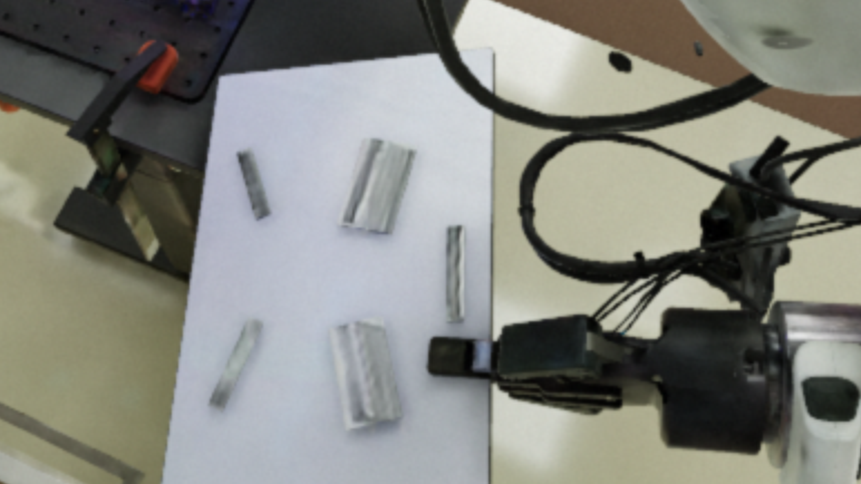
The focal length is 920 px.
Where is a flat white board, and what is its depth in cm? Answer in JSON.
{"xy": [262, 404], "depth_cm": 54.9}
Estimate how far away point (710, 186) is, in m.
1.506
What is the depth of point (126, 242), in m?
1.381
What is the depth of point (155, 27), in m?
0.707
